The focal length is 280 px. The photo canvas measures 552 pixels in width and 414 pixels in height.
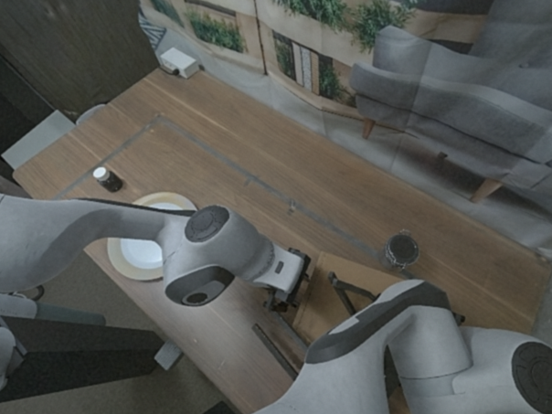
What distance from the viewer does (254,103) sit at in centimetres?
103.8

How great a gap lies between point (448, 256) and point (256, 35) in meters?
0.824

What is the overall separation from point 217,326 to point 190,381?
95.6cm

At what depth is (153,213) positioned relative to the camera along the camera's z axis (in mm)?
502

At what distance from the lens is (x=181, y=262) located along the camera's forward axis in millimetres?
444

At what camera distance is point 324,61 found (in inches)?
26.51

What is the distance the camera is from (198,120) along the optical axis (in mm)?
1023

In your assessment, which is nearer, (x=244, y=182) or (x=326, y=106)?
(x=326, y=106)

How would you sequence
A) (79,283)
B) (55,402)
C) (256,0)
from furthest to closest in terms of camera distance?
(79,283)
(55,402)
(256,0)

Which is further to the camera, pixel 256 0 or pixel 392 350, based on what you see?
pixel 256 0

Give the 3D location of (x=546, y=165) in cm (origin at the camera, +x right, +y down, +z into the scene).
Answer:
(55.2, -8.4, 55.0)

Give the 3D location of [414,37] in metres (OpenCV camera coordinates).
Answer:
(0.243, -0.298, 0.473)

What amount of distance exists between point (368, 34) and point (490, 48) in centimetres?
21.1

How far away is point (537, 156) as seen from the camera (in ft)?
1.803

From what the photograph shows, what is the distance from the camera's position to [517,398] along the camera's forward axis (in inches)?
11.68

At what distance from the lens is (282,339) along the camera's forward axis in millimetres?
695

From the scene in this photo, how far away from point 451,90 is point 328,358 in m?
0.558

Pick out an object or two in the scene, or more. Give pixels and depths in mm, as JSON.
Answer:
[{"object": "white power strip box", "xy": [184, 65], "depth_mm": 1088}, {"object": "black router", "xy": [340, 291], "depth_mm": 561}, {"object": "dark cylindrical container", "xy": [403, 255], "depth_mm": 668}]
